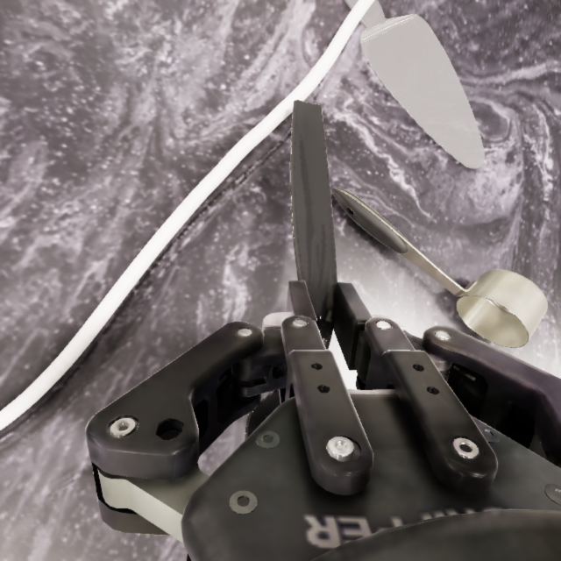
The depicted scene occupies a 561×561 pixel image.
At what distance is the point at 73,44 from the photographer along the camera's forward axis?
0.870ft

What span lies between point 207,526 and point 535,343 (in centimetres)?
25.3

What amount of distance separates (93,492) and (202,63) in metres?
0.277

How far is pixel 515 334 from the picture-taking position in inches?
9.17

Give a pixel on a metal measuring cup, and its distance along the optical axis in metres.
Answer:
(482,306), 0.249 metres

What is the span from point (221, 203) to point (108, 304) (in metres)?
0.093

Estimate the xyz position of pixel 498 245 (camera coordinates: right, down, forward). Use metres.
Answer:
(0.146, -0.023, 0.260)

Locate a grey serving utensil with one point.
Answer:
(427, 80)

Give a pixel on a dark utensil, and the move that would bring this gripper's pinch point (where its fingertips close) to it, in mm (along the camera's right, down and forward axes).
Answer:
[319, 204], offset (3, -48, 21)

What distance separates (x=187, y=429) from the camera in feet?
0.273

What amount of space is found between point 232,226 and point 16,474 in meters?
0.183

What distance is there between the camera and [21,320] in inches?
8.87

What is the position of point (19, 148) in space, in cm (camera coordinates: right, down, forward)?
(-16.6, -8.4, 24.7)

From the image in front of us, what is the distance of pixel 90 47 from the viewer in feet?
0.872

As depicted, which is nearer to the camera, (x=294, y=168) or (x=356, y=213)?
(x=294, y=168)

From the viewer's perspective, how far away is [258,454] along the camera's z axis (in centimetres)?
8.2

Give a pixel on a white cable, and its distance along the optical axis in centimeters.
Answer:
[67,354], 20.7 centimeters

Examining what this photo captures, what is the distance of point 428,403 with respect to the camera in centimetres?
8.9

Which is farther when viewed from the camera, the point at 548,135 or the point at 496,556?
the point at 548,135

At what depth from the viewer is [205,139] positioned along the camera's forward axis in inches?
10.18

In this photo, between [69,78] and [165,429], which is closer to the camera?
[165,429]
